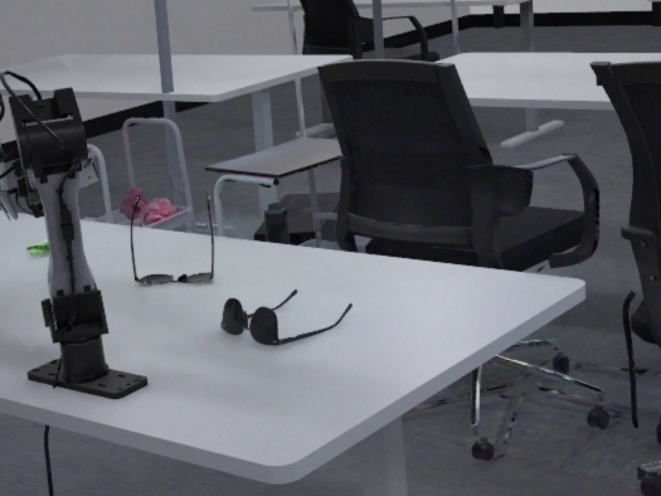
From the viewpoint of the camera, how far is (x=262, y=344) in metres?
2.100

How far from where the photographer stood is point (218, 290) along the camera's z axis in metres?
2.397

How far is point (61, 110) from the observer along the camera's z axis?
1.877 metres

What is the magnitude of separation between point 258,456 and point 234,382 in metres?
0.270

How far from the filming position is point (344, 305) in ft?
7.377

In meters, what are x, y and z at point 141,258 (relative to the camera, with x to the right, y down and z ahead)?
(-0.369, 0.021, 2.648)

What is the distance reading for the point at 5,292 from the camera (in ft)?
8.231

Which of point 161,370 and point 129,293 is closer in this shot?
point 161,370

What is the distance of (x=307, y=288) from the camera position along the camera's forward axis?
7.727 feet

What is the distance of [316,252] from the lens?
257.3 centimetres

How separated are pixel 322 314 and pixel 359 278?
0.618ft

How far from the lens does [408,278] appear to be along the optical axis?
2357 mm

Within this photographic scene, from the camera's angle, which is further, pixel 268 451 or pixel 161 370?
pixel 161 370

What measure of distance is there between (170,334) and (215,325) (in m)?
0.076

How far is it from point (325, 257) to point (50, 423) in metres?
0.763

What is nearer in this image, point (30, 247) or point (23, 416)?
point (23, 416)

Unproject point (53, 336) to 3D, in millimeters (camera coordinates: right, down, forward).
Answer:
(-403, 129, 1963)
